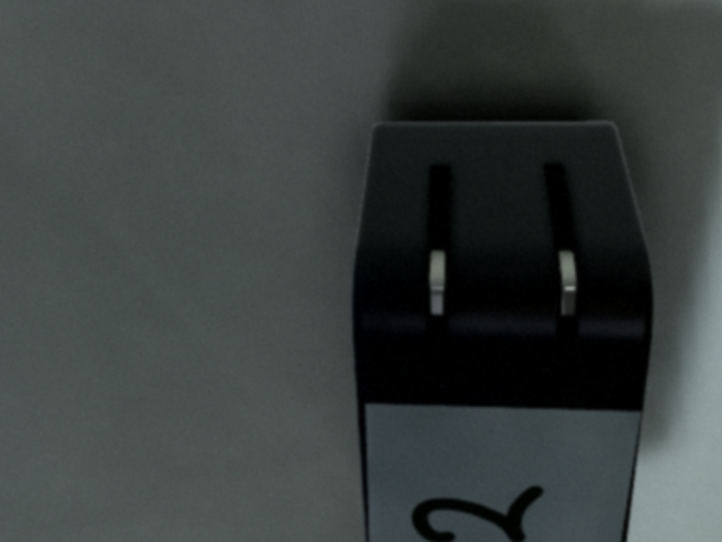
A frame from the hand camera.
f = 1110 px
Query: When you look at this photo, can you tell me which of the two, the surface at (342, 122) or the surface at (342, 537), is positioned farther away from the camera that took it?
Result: surface at (342, 537)
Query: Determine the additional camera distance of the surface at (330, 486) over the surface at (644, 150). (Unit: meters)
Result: 0.037
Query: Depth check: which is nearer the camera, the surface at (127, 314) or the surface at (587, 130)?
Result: surface at (587, 130)
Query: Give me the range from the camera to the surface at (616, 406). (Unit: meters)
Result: 0.112
